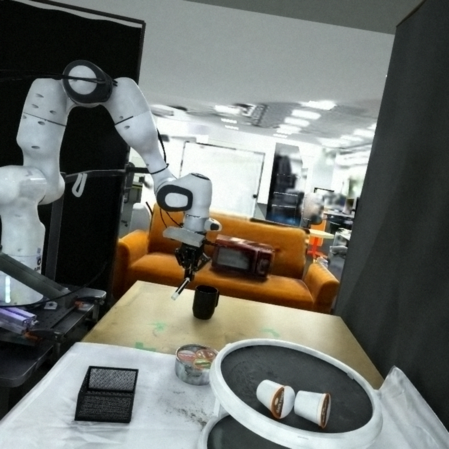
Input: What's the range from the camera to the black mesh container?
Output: roughly 72.6 centimeters
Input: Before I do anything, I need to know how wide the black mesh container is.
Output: roughly 10.8 centimeters
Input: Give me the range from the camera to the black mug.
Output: roughly 127.3 centimeters
